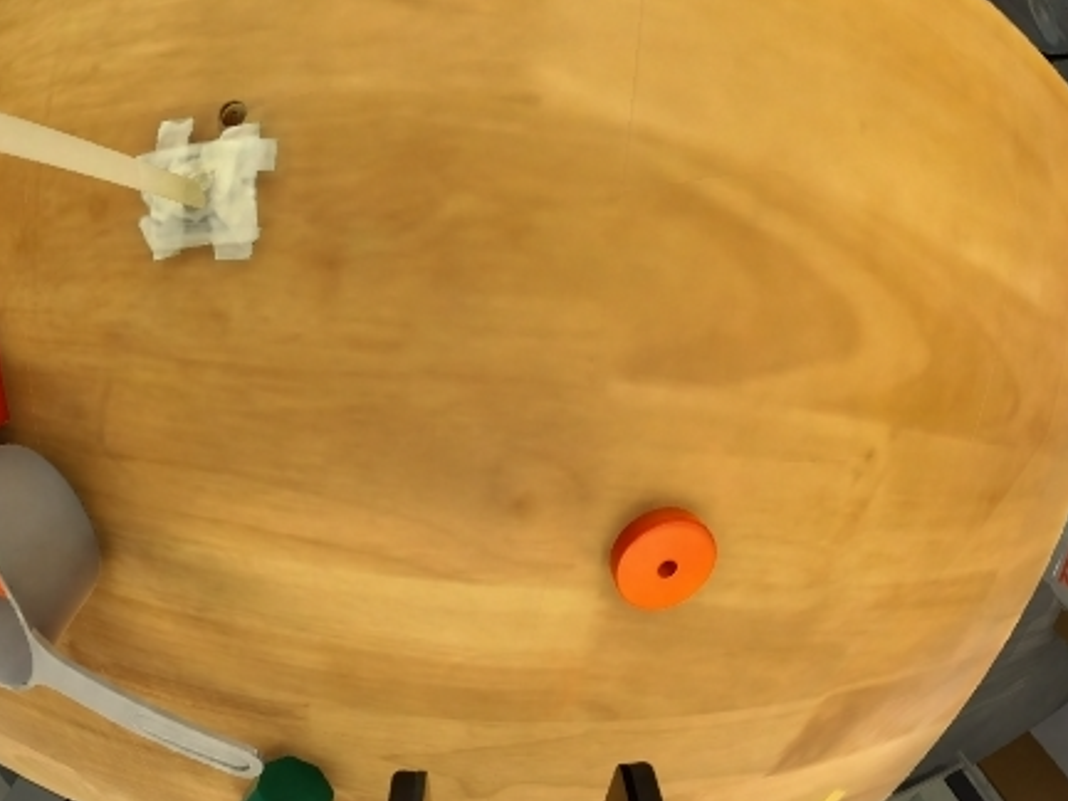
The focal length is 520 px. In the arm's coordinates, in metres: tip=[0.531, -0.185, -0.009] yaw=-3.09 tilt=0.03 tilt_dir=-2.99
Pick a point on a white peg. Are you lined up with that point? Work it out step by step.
White peg: pixel (191, 189)
Where the gripper would land: (496, 567)
Gap right in the image ≈ -0.085 m
Gap up in the image ≈ 0.126 m
Image right, in the arm's axes = (cos(yaw), sin(yaw)) = (cos(-3.09), sin(-3.09)) = (-0.999, -0.052)
Image up, in the arm's axes = (-sin(yaw), cos(yaw)) = (0.052, -0.999)
Move = gap right · image right + gap up · image up = -0.085 · (-0.999, -0.052) + 0.126 · (0.052, -0.999) = (0.091, -0.121) m
Goal = tip + move = (0.531, -0.185) + (0.091, -0.121) = (0.622, -0.306) m
Distance to move = √(0.091² + (-0.121)²) = 0.151 m
Lined up (within 0.02 m)? 0.151 ≥ 0.02, so no
